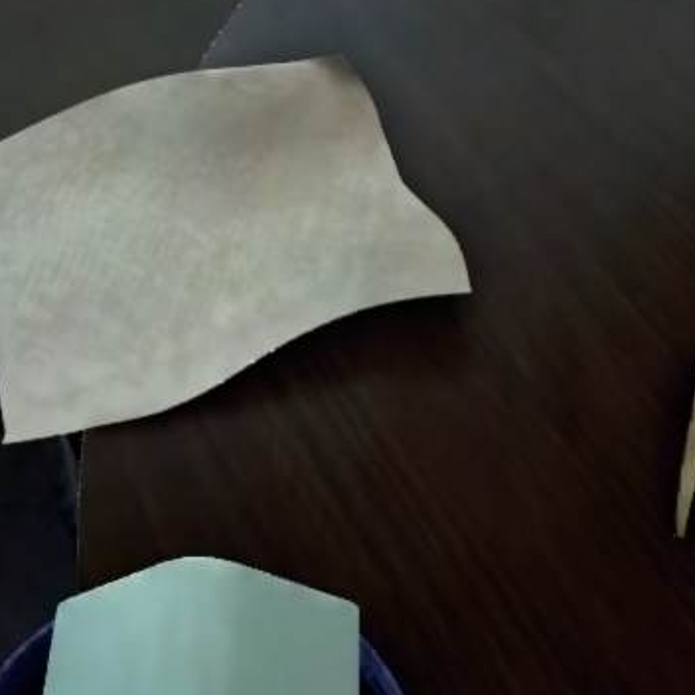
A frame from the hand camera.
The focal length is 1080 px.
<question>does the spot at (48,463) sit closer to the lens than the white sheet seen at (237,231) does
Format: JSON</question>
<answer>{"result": false}</answer>
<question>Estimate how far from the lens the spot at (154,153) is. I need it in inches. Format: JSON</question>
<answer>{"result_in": 12.5}</answer>
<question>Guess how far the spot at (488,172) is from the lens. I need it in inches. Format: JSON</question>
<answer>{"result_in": 12.6}</answer>
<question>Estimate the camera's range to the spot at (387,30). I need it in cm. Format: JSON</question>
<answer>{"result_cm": 35.7}</answer>
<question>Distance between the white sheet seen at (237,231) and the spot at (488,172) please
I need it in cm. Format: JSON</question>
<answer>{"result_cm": 7.7}</answer>
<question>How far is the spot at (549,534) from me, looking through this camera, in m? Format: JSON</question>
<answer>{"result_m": 0.251}</answer>
